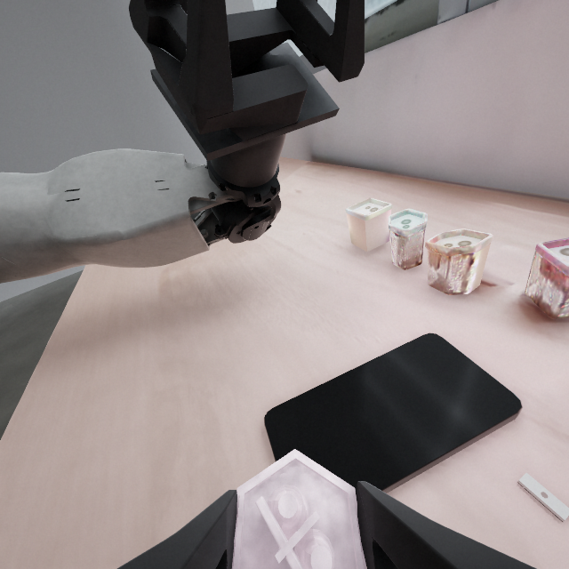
Query: What's the camera depth reading for the pink glittery container @ (550,280)? I need it in centimeters.
Result: 19.4 centimetres.
Query: What's the camera depth reading for the cream tapered block? I need it in centimeters.
Result: 30.5 centimetres.
Query: What's the camera depth reading for the small metal blade @ (534,489)? I need it in centimeters.
Result: 12.9 centimetres.
